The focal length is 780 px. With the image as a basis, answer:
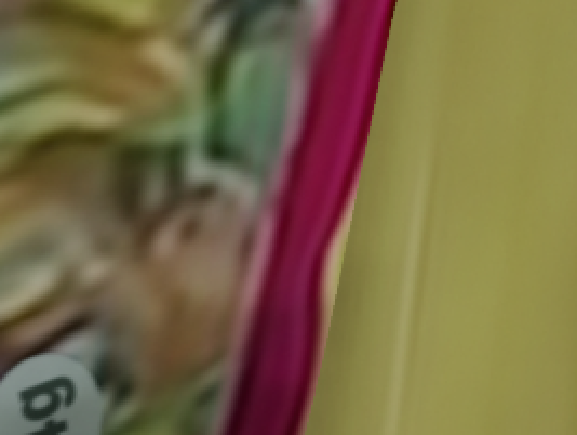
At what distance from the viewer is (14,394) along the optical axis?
0.336 feet

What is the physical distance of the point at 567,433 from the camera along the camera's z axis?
206 millimetres

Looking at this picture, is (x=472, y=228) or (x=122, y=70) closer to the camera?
(x=122, y=70)

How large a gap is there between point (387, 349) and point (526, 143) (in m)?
0.06

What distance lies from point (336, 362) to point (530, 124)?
79 mm

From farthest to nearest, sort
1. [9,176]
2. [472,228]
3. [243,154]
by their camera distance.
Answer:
[472,228]
[243,154]
[9,176]

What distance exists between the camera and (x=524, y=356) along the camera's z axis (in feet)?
0.65

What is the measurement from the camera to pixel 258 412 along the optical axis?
126 millimetres

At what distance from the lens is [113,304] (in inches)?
4.29

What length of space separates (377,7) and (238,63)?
3.2cm

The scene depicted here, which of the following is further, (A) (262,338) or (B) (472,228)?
(B) (472,228)

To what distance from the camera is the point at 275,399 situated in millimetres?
128

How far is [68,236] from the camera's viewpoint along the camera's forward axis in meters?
0.10

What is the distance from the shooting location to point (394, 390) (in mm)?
177

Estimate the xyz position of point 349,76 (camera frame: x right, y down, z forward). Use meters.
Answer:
(0.010, -0.024, 0.132)

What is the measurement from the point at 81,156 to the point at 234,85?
0.03m

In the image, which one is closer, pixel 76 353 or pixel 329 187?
pixel 76 353

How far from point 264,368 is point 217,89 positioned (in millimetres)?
45

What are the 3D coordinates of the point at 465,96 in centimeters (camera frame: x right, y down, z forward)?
(4.3, -2.9, 18.3)

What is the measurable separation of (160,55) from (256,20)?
1.8 centimetres

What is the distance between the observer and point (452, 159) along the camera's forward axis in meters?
0.18

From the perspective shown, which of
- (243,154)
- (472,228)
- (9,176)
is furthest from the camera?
(472,228)

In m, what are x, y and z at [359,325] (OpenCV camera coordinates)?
(0.016, 0.024, 0.172)
